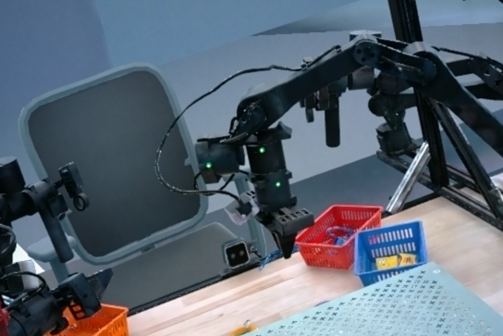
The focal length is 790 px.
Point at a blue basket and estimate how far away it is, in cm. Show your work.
Pixel: (364, 253)
Endpoints: (354, 260), (426, 247)
Apparent size = sqrt((426 - 354)^2 + (260 - 247)^2) = 73 px
True size ≈ 11.6 cm
Depth = focal length * true size / apparent size = 790 * 11.6 / 73 = 125.5 cm
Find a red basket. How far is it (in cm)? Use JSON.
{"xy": [342, 256], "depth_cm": 136.2}
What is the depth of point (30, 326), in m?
1.05
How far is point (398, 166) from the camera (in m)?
1.75
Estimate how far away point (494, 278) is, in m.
1.24
